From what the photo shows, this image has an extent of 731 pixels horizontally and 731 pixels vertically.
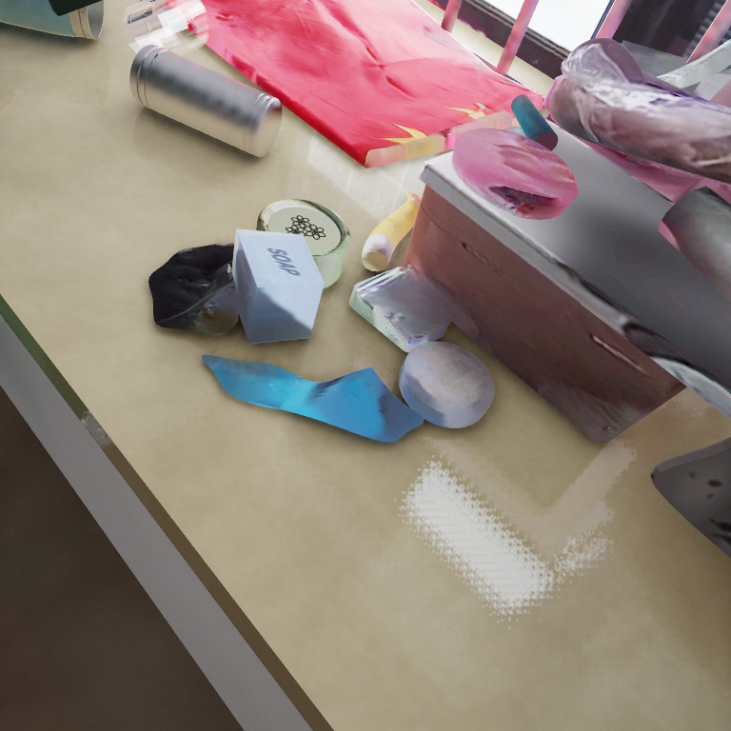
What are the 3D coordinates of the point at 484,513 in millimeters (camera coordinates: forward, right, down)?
(417, 88, 109)

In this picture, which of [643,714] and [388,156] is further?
[388,156]

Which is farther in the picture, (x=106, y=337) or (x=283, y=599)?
(x=106, y=337)

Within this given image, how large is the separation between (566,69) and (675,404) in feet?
1.065

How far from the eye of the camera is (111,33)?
725mm

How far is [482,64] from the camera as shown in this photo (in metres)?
0.945

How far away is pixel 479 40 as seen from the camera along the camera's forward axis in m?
1.059

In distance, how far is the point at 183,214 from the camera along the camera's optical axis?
1.774 feet

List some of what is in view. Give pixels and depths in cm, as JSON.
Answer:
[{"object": "silvery square block", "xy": [381, 301], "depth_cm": 50.4}, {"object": "silver metallic cylinder", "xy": [165, 84], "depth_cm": 59.0}, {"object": "blue packet", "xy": [349, 396], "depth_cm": 40.6}, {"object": "thick round disc", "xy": [439, 380], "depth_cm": 46.4}, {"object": "small soap box", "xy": [260, 265], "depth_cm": 42.9}]

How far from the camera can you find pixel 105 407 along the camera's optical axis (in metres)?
0.393

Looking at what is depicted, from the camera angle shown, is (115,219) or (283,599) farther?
(115,219)

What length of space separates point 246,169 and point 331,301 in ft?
0.672

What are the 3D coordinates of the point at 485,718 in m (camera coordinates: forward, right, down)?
(0.330, 0.070, 0.205)

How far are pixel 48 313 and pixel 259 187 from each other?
25.8cm

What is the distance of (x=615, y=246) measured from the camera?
0.437 m

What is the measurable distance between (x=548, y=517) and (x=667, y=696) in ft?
0.426

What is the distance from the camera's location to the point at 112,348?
425mm

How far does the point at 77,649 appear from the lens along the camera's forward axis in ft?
2.376
